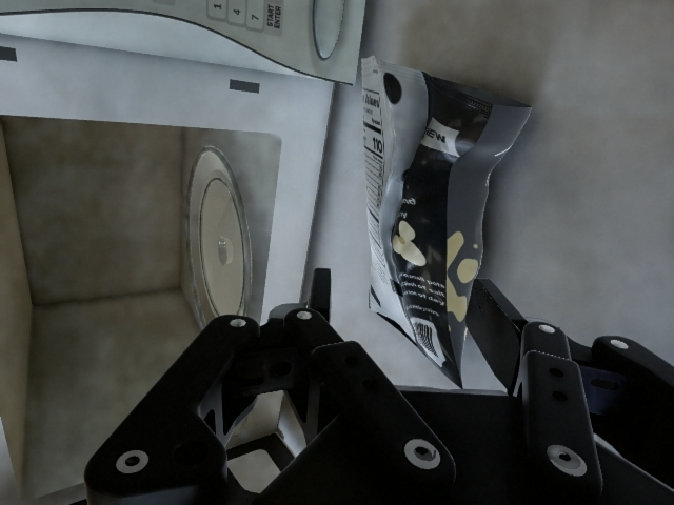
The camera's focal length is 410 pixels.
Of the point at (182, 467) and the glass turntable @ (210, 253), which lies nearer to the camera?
The point at (182, 467).

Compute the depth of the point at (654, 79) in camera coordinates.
6.6 inches.

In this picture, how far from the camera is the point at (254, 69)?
12.1 inches.

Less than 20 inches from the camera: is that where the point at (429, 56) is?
Yes.

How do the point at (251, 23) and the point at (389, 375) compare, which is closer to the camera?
The point at (251, 23).

